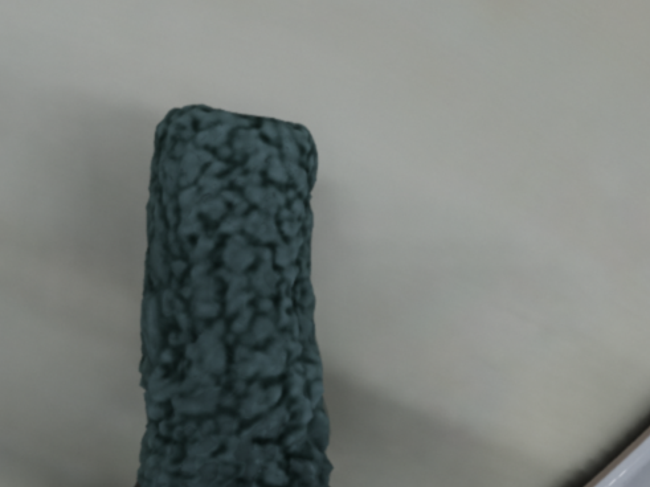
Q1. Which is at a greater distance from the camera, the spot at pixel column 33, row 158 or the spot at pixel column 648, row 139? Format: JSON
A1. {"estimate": "spot at pixel column 648, row 139"}

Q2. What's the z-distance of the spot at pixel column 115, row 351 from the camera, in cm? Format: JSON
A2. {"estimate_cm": 17}

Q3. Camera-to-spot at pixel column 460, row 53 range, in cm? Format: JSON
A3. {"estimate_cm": 18}

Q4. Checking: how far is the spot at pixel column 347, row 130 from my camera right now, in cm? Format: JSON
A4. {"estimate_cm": 18}

